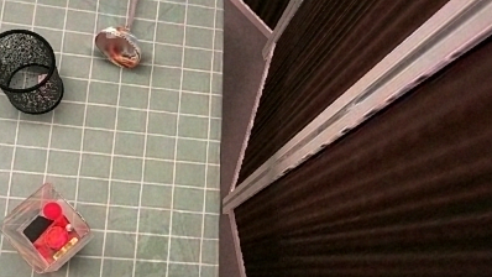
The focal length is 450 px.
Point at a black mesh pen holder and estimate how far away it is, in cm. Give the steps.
Pixel: (42, 84)
Edges: (3, 91), (51, 48)
Size in the image = √((51 − 3)² + (91 − 48)²) = 64 px
Physical size ≈ 8.6 cm
Distance from the camera = focal length × physical size / size in the image = 450 × 8.6 / 64 = 60.5 cm
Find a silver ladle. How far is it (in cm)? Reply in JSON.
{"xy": [113, 42], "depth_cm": 70.3}
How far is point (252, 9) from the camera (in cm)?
147.1
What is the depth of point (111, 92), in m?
0.705
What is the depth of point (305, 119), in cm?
79.4
